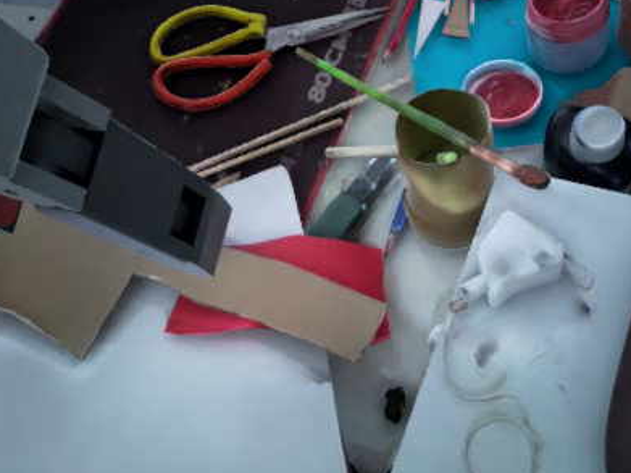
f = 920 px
[INFO] the green utility knife seen at [331, 223] depth value (centimeters): 68
[INFO] closer: the pink paint jar seen at [557, 28] or the white charger seen at [507, 242]: white charger
[INFO] the spot at [296, 404] range from camera (centimeters): 58
[INFO] depth order the spot at [528, 28] vs the spot at [578, 220] - farther: spot at [528, 28]
[INFO] dist the white charger seen at [507, 242] to the scissors seen at [305, 34] (centimeters): 31
[INFO] the pink paint jar seen at [557, 28]–the spot at [481, 401] distance (centimeters): 30
[INFO] the spot at [254, 129] range from camera (centimeters): 74
[INFO] camera-nearest of the scissors seen at [305, 34] and the spot at [481, 401]: spot at [481, 401]
